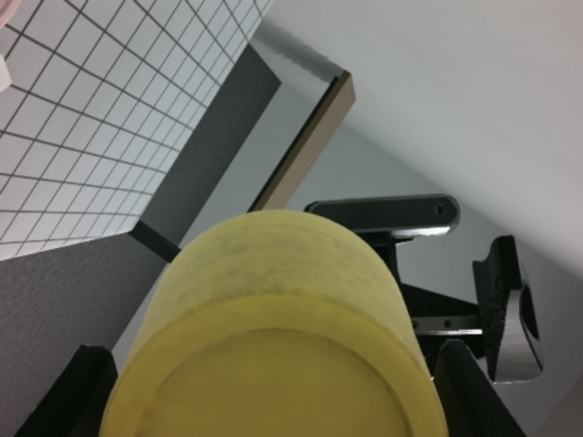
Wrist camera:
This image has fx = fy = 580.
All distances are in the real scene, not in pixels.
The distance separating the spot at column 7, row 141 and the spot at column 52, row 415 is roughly 18.2 inches.
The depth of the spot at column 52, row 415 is 3.6 inches.
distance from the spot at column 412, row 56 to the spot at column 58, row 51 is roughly 39.1 inches
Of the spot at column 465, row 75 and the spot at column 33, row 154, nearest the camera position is the spot at column 33, row 154.
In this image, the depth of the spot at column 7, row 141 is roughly 19.5 inches.
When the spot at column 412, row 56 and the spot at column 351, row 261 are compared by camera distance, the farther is the spot at column 412, row 56.
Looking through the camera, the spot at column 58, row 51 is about 19.0 inches away.
